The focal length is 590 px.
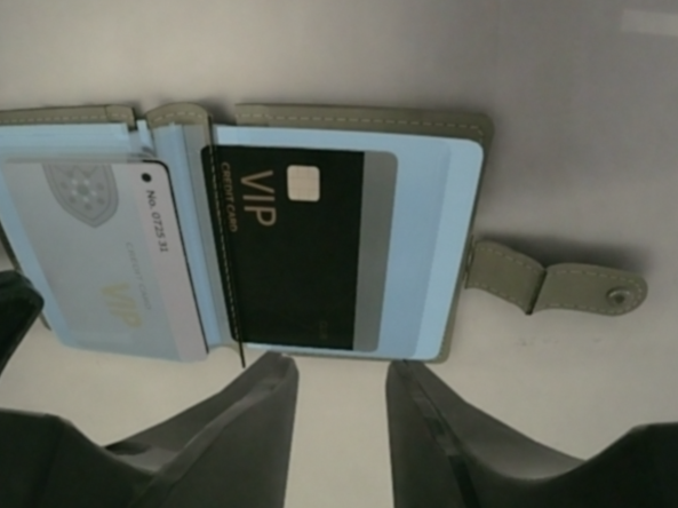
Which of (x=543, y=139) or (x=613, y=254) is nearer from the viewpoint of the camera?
(x=543, y=139)

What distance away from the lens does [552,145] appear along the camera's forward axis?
154 millimetres

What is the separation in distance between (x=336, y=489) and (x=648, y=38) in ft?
0.897

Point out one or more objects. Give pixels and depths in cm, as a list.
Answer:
- black vip card (305,236): 17.5 cm
- card holder (98,239): 16.8 cm
- silver vip card (184,322): 19.1 cm

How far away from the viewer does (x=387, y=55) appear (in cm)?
14.0

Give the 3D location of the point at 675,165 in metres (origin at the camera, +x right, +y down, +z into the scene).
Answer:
(0.099, -0.027, 0.153)

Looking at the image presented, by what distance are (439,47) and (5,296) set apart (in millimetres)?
149

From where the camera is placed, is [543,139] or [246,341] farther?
[246,341]

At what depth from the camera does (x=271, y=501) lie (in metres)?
0.108

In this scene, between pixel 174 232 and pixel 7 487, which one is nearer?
pixel 7 487

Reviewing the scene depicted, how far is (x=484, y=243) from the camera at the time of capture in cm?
17.5

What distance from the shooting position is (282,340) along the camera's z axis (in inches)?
8.27

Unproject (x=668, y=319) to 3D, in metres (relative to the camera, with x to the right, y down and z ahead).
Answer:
(0.125, 0.024, 0.197)

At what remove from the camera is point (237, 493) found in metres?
0.077

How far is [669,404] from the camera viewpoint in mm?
236

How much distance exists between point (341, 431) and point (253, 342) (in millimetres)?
80

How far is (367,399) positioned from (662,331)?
12.5 centimetres

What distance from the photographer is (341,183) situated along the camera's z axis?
16.1 cm
